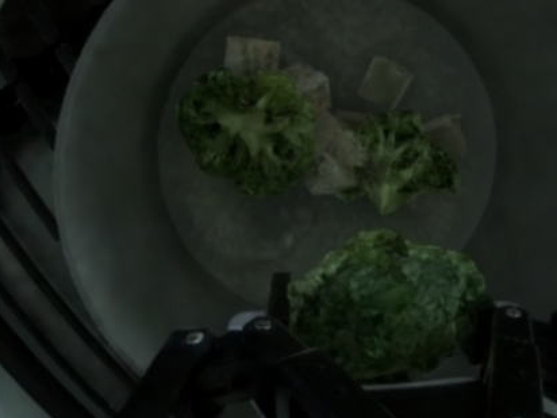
**Question:** In the left-right direction, how far is the broccoli floret at [229, 126] from the fingers?
**Answer:** left 5.5cm

**Question:** vertical gripper-frame offset to the broccoli floret at [229, 126]?
**Answer:** up 6.1cm

**Question:** please estimate depth for the broccoli floret at [229, 126]
**Answer:** 17.5cm

